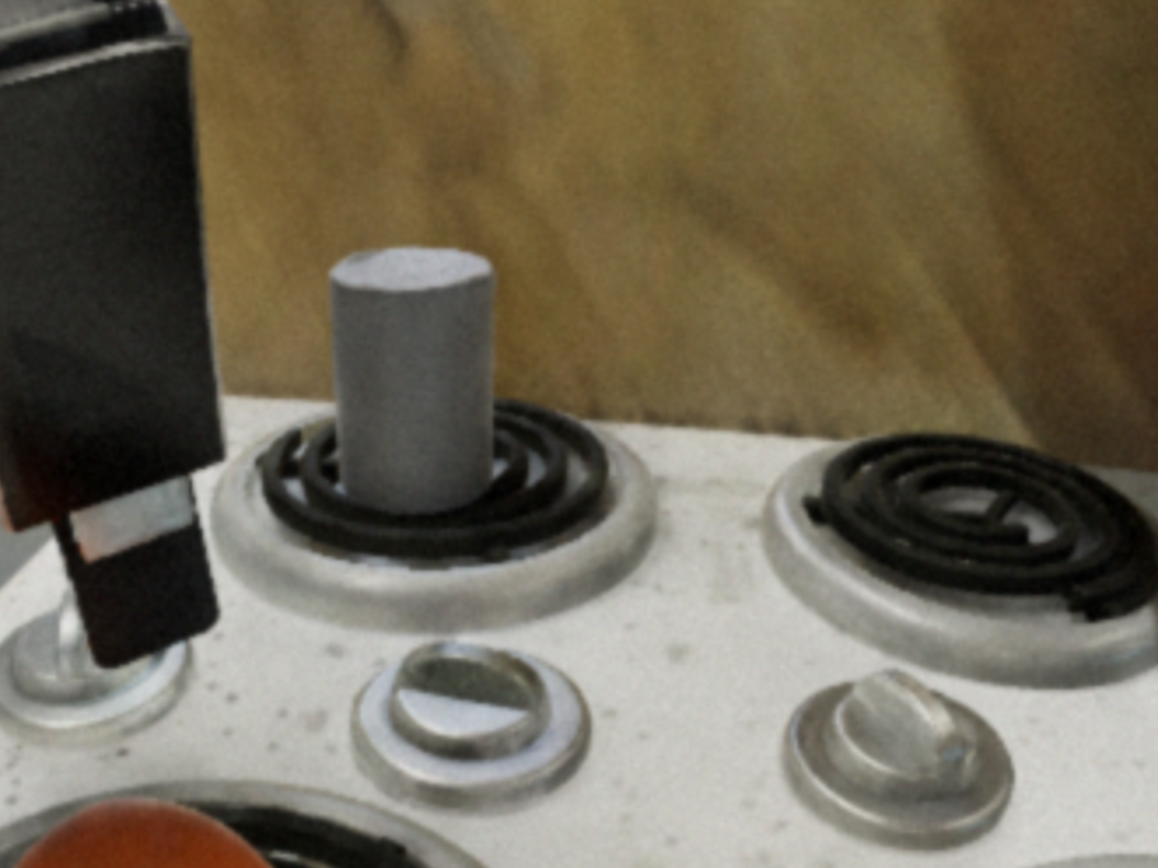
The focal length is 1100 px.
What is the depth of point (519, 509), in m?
0.299
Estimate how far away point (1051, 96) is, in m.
0.312
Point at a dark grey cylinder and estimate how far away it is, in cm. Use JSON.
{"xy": [421, 435], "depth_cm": 27.9}
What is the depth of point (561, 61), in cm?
33.8
